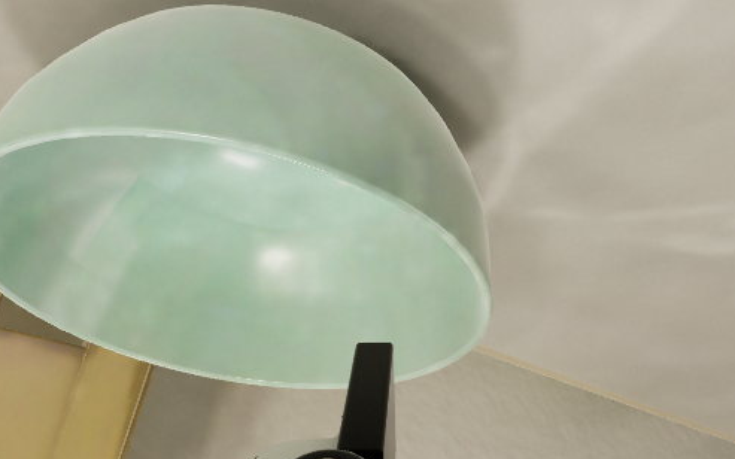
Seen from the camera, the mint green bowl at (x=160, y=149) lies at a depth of 31 cm.
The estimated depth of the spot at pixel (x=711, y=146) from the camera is 28 cm.
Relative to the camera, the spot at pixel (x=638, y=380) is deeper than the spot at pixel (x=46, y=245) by 16 cm.
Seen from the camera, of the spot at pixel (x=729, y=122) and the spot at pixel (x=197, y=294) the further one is the spot at pixel (x=197, y=294).
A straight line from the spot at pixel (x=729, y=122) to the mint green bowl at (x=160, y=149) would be 19 cm long.
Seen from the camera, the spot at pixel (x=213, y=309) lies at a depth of 32 cm.
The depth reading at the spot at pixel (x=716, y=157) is 29 cm.
